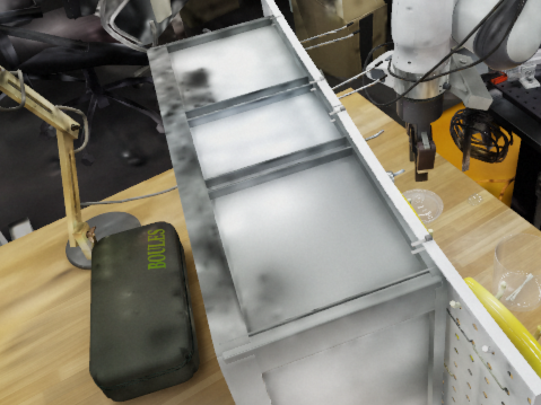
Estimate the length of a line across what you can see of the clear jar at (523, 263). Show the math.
True size ~ 12.3 cm
Edge pixels: (520, 311), (526, 233)
Apparent size = sqrt((526 - 520)**2 + (311 - 233)**2) = 78 px
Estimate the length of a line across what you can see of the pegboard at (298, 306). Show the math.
True size ~ 21.6 cm
Edge pixels: (214, 349), (433, 239)
Apparent size = sqrt((433 - 214)**2 + (349 - 239)**2) = 245 px
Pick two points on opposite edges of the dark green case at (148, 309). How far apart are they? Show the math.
True size ~ 16.0 cm
Edge pixels: (90, 318), (191, 304)
Apparent size = sqrt((191 - 90)**2 + (318 - 304)**2) = 102 px
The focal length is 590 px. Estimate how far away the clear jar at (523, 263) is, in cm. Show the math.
Distance from the camera = focal length * true size / apparent size = 590 * 12.3 / 78 = 93.0 cm
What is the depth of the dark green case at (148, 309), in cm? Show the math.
Distance from the camera = focal length * true size / apparent size = 590 * 16.0 / 102 = 92.5 cm
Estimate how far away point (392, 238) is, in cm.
57.3
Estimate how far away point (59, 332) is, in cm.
102.2
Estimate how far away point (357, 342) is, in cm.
55.7
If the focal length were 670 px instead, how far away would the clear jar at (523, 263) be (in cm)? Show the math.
Distance from the camera = focal length * true size / apparent size = 670 * 12.3 / 78 = 105.7 cm
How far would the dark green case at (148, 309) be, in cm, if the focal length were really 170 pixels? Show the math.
Distance from the camera = focal length * true size / apparent size = 170 * 16.0 / 102 = 26.7 cm
